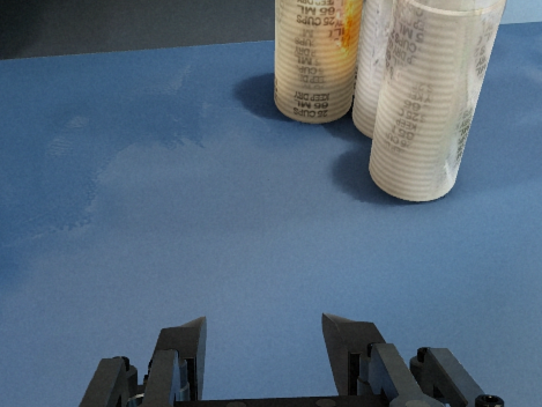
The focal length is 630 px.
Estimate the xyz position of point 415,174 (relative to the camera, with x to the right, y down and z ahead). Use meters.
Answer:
(0.086, -0.017, 0.372)

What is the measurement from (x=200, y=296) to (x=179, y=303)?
1.2cm

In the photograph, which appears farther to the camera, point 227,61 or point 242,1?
point 242,1

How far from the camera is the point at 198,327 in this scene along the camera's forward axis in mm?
198

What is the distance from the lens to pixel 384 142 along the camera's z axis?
14.67 inches

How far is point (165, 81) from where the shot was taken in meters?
0.481

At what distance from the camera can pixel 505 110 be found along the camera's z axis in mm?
460

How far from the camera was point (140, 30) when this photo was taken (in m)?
1.118

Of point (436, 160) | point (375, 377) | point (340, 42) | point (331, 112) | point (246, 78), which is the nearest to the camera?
point (375, 377)

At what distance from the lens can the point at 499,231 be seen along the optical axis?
1.219ft

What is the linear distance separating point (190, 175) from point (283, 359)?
14.7 cm

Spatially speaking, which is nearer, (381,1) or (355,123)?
(381,1)

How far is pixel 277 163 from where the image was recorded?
413 mm

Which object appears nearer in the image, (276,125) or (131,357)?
(131,357)

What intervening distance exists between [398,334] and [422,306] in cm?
2.3

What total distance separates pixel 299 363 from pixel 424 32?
17.4cm

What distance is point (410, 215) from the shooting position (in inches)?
14.97

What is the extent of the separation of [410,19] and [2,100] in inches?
12.04

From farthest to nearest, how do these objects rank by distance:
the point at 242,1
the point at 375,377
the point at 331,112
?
1. the point at 242,1
2. the point at 331,112
3. the point at 375,377

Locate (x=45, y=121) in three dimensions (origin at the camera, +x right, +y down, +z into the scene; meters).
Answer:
(-0.160, -0.058, 0.442)

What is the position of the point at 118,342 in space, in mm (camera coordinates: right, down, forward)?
(-76, 70, 312)

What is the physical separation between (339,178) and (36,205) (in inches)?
7.46

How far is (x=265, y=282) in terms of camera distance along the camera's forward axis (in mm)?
341
